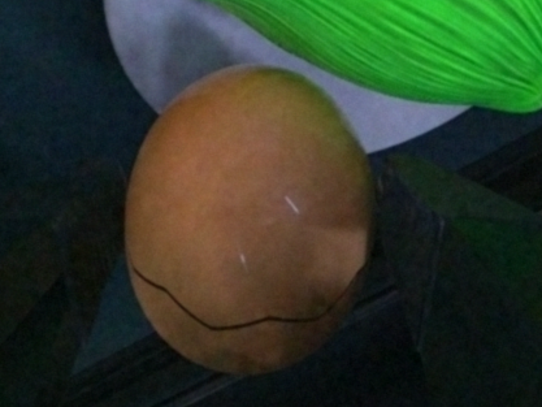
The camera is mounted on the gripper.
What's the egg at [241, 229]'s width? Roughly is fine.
4 centimetres
